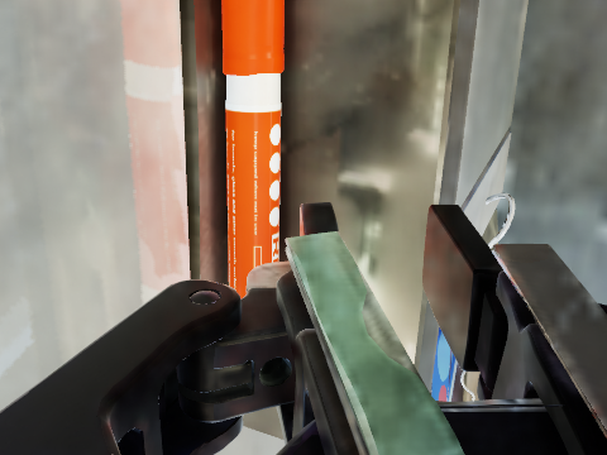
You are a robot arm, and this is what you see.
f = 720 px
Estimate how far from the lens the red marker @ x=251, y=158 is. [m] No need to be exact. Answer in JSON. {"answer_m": 0.21}
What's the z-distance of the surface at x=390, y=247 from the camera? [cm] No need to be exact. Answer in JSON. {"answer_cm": 22}
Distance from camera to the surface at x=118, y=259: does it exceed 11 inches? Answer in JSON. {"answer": false}
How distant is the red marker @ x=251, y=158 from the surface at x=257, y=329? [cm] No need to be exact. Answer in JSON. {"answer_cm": 10}
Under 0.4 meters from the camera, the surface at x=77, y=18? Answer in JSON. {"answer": true}
